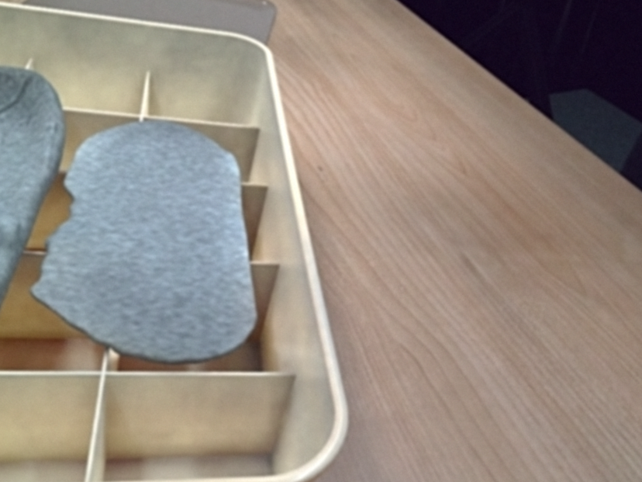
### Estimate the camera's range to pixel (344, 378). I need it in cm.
28.8 centimeters

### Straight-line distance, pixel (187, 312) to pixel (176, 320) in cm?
0.5 centimeters

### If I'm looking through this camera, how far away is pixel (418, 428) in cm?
27.4 centimeters

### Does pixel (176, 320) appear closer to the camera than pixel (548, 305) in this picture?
Yes

